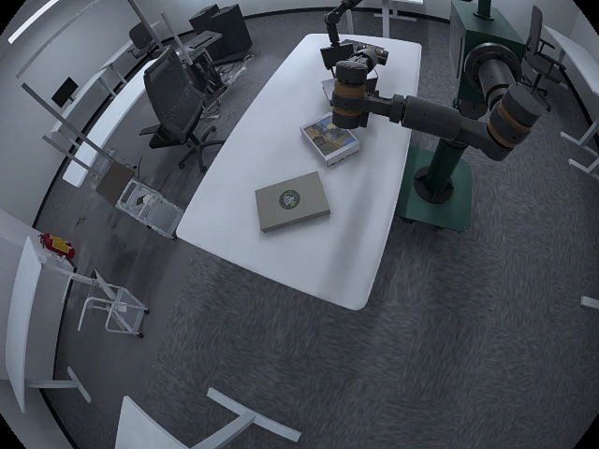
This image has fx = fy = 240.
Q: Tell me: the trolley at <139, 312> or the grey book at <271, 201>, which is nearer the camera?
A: grey book
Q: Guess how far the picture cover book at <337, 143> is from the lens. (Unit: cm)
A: 87.2
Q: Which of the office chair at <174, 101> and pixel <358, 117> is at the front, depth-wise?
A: pixel <358, 117>
